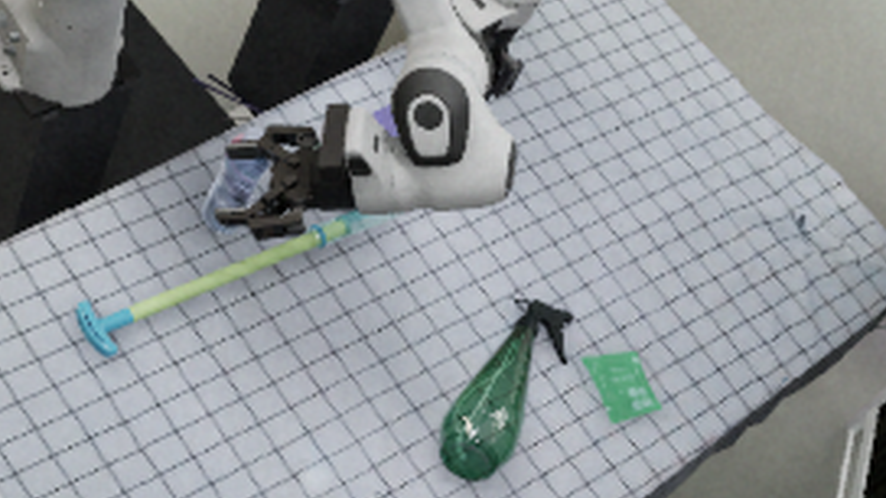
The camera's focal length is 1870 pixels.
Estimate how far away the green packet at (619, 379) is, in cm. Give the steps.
Real span ≈ 9.1 cm
Edge pixels: (608, 355), (635, 416)
Span in the image = sqrt((635 - 608)^2 + (416 - 355)^2) = 67 px
Distance from the camera = focal length * real span / span in the image = 1870 * 9.1 / 67 = 254.0 cm
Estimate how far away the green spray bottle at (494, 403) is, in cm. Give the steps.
Real span ≈ 8.6 cm
Edge pixels: (462, 387), (523, 418)
Span in the image = sqrt((523 - 462)^2 + (418 - 387)^2) = 68 px
Distance from the camera = focal length * real span / span in the image = 1870 * 8.6 / 68 = 236.5 cm
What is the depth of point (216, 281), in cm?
235.8
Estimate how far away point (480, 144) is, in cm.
203.9
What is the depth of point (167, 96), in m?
3.22
